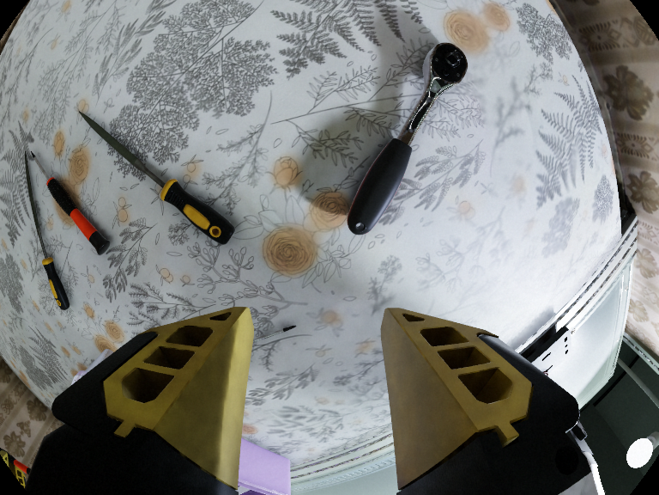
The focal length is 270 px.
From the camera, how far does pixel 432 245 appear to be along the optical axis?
0.196m

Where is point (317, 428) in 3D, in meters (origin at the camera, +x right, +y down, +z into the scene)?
(-0.015, 0.223, 0.279)

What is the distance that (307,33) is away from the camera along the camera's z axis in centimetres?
13.5

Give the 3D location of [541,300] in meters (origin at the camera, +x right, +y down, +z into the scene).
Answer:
(0.237, 0.059, 0.231)

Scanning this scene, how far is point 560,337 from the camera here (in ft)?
0.747

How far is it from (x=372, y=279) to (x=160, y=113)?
0.659 feet

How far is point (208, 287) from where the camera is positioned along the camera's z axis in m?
0.198

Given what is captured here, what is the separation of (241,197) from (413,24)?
173mm

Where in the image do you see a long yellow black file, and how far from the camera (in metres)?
(56,285), 0.176 metres

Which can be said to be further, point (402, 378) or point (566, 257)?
point (566, 257)

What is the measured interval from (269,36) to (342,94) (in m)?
0.064

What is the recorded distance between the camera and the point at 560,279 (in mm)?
224

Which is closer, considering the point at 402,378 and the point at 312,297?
the point at 402,378

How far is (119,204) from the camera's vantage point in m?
0.167

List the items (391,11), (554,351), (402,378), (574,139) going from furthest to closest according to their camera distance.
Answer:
1. (554,351)
2. (574,139)
3. (391,11)
4. (402,378)

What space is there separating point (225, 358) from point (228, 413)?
0.057 ft

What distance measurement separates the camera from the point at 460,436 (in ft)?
0.116

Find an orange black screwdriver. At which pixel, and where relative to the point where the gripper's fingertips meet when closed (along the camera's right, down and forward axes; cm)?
(75, 212), offset (-21.3, -5.5, 6.0)

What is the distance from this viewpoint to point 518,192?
0.602 feet
